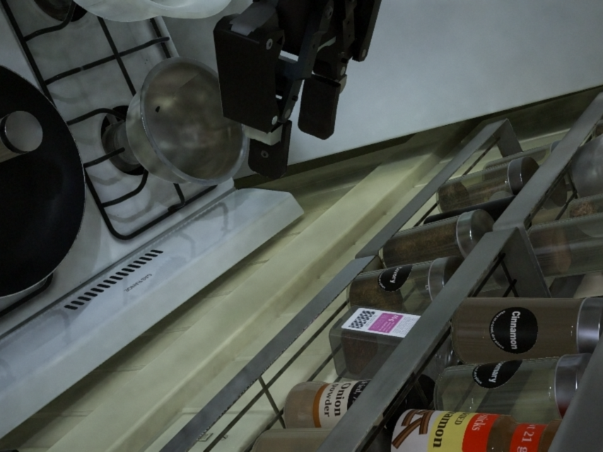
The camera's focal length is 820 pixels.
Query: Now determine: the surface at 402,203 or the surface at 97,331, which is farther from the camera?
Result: It would be the surface at 402,203.
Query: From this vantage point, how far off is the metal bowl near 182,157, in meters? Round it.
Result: Approximately 1.16 m.
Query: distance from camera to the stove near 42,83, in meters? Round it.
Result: About 1.04 m.
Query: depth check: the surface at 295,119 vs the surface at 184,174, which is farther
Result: The surface at 295,119, by depth.
